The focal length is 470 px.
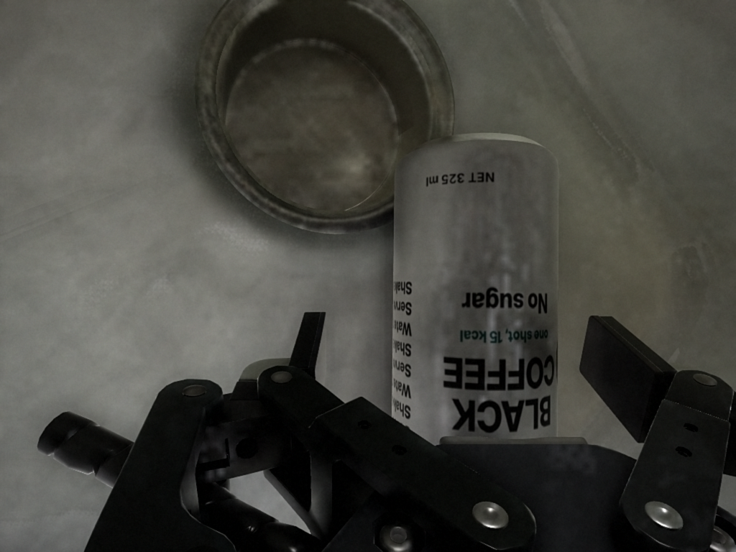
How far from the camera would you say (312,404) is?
3.89 inches

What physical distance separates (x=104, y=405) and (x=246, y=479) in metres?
0.057

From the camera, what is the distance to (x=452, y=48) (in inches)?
7.87

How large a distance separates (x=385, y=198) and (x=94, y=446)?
13.3 cm

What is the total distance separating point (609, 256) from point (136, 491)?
22.1 centimetres

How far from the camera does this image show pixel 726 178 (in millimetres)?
200

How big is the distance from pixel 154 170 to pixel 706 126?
21.4 centimetres

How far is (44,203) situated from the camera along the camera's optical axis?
0.158 metres

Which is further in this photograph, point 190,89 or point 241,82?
point 241,82

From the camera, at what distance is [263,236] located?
0.179 m

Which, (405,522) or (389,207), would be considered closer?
(405,522)

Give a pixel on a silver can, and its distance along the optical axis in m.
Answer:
(486, 281), 0.143 m

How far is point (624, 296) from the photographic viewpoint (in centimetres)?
23.0

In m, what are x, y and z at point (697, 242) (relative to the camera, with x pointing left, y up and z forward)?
(-0.158, 0.016, 0.228)

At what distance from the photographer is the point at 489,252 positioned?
14.3cm

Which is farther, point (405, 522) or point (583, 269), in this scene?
point (583, 269)

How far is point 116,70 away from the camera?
163mm

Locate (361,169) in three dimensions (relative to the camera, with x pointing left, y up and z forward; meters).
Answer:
(0.003, 0.052, 0.230)
